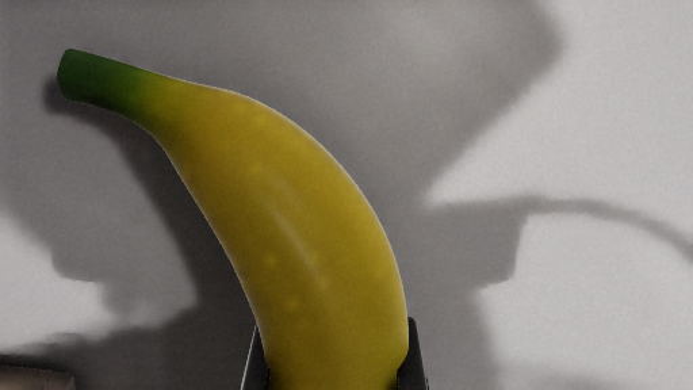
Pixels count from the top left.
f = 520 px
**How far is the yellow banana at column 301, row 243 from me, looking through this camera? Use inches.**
3.9 inches

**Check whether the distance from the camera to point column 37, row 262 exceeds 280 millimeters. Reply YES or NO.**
NO

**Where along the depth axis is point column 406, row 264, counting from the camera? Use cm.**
16.3 centimeters

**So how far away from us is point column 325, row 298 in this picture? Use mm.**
105 millimeters

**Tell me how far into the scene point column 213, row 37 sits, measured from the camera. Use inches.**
5.1 inches

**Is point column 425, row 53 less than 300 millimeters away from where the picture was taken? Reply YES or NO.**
YES

